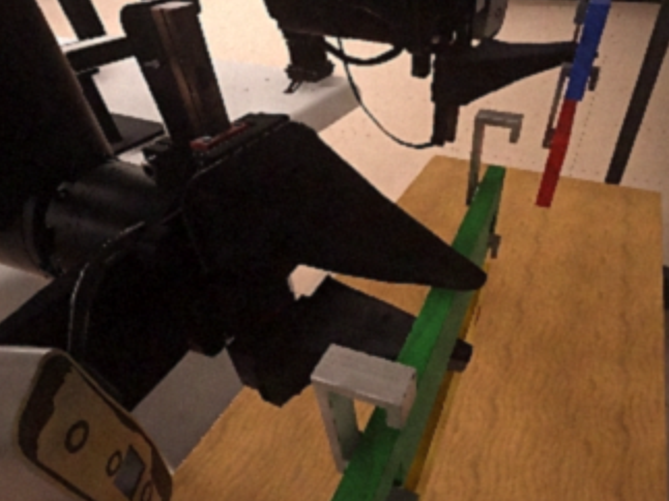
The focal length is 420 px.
The red slat seen at (545,191) sits deeper in the scene than the blue slat seen at (587,46), by 4.2 cm.
From the red slat seen at (545,191) to the blue slat seen at (587,46) it is 6.8 cm.
Comparing the surface at (276,365) with the surface at (545,441), the object at greater depth is the surface at (545,441).
Measured in 3D, the distance from the surface at (282,338) to the surface at (491,67) is 19.5 cm.
The surface at (276,365) and the surface at (11,102) sit about 12.2 cm from each other.
The surface at (282,338) has a depth from the camera of 17.5 cm.
